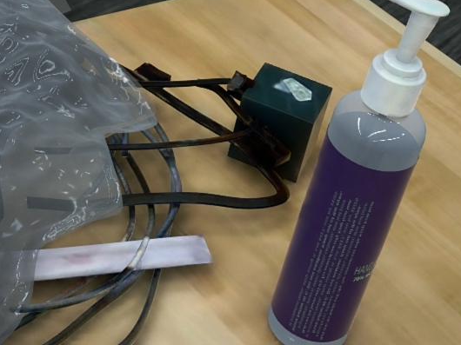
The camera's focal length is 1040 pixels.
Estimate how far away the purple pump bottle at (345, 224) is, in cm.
52.6
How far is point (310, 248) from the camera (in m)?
0.533
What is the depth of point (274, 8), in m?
0.878
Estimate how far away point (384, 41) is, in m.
0.873
